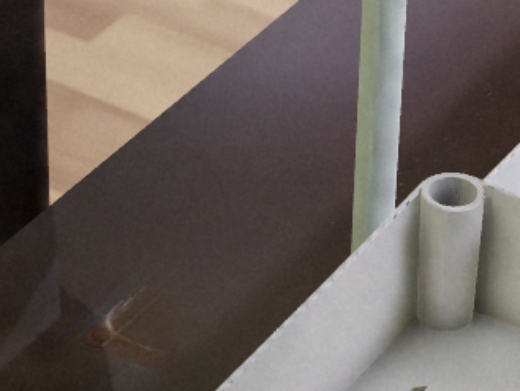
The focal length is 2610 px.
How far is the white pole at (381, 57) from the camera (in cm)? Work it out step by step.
True size ≈ 1.2 cm
Opposite edges: (360, 56), (403, 58)
Apparent size = √((403 − 360)² + (58 − 56)²) = 43 px
Depth = focal length × true size / apparent size = 2610 × 1.2 / 43 = 72.8 cm
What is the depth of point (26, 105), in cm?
102.3
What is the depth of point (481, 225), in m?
0.711
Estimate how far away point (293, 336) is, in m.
0.663
